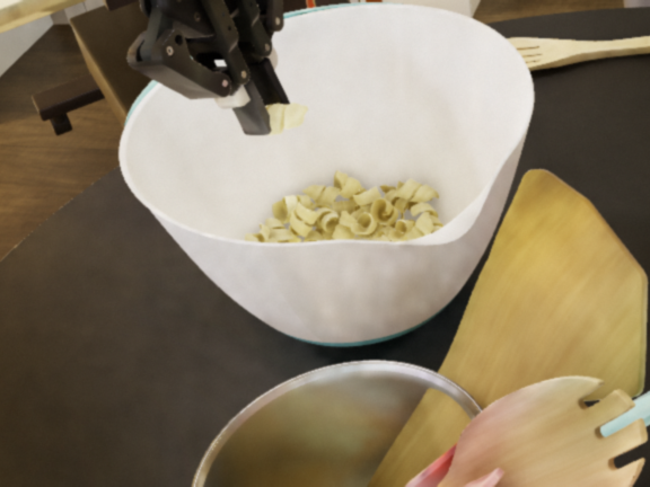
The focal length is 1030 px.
What depth would a depth sensor at the camera report for the slotted wooden utensil seen at (545,53)? Give it in cm. Answer: about 99.0 centimetres
Between the slotted wooden utensil seen at (545,53) and the spot at pixel (624,170), how far is it? Give it in cm. Answer: about 19.6 centimetres
Find the distance between the spot at pixel (403,421) and the camera. Give it in cm. Answer: about 52.8 centimetres
Is the spot at pixel (370,467) nearer to the camera than the spot at pixel (123,388), or the other way round? Answer: the spot at pixel (370,467)
Compare the depth of the spot at pixel (624,170) and the spot at pixel (495,437). Which is farther? Answer: the spot at pixel (624,170)
